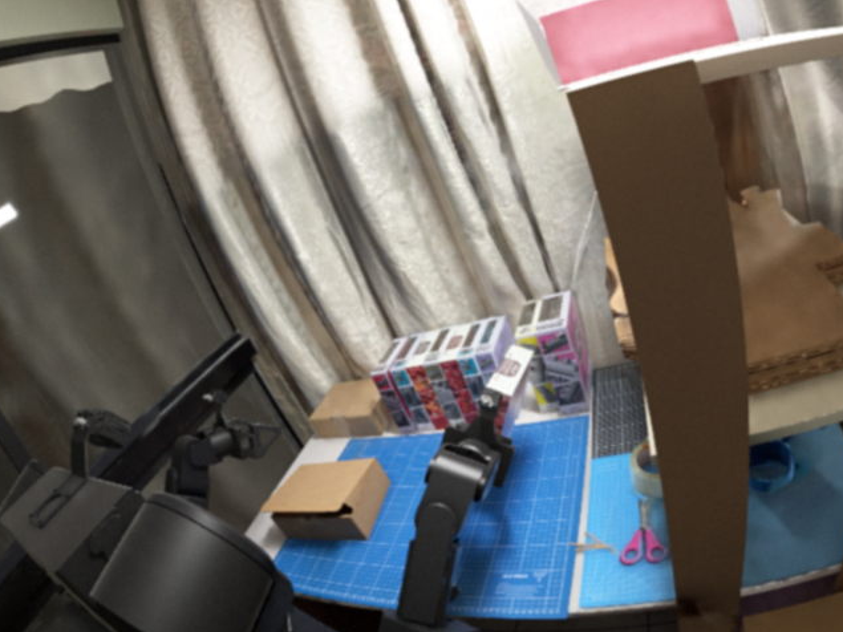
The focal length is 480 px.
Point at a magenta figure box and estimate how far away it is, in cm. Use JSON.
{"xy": [559, 331], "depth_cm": 87.7}
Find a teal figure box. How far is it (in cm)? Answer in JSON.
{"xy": [469, 371], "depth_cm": 97.4}
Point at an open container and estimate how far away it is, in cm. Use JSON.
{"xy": [594, 4], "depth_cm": 38.7}
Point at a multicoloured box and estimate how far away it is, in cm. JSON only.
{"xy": [392, 392], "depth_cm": 104.2}
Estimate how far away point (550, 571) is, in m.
0.62
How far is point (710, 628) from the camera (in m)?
0.49
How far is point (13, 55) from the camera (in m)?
0.65
